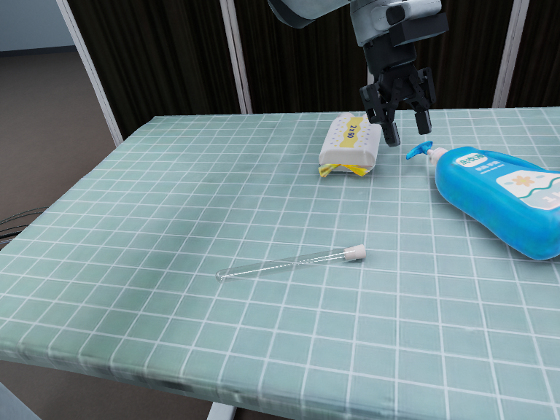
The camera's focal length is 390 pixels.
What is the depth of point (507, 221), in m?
0.49
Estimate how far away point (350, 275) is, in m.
0.52
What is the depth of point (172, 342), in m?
0.48
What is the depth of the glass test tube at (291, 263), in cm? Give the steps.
Actual size ~ 19.6 cm
Edges: (215, 277), (355, 252)
Size in pixels = sqrt((355 - 215)**2 + (277 - 252)**2) = 142 px
Distance = focal length * actual size / size in pixels = 390 * 19.6 / 142 = 53.8 cm
